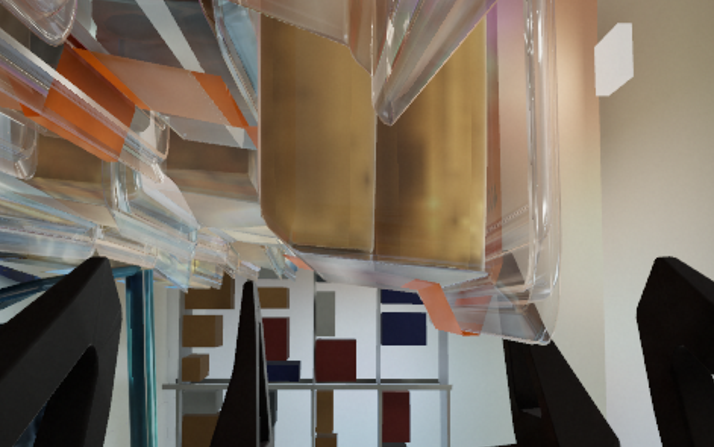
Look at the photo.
Operator: Estimate how far the spot at pixel [657, 323] lies from the spot at pixel [537, 426] in the physical scene. Spell it out.
Robot: fifteen centimetres
Operator: If I'm looking through this camera, how far away is the spot at pixel [657, 323]? Spell it out.
Robot: thirteen centimetres
Operator: Find the depth of the spot at pixel [106, 82]. Spell it out.
Robot: twenty-four centimetres
Operator: How far does the camera sit from the spot at pixel [537, 426]? Spell it out.
Robot: twenty-seven centimetres
Operator: Does the camera see the spot at pixel [531, 415] from a shorter distance than the spot at pixel [6, 415]? (Y/N)
Robot: N
Operator: What's the depth to the spot at pixel [96, 379]? Spell it out.
Robot: twelve centimetres
Operator: In this picture, how far from the camera is the spot at pixel [20, 379]? Spell it out.
Robot: nine centimetres
Operator: How far is the spot at pixel [20, 379] to the spot at pixel [96, 379]? Spell it out.
Robot: three centimetres
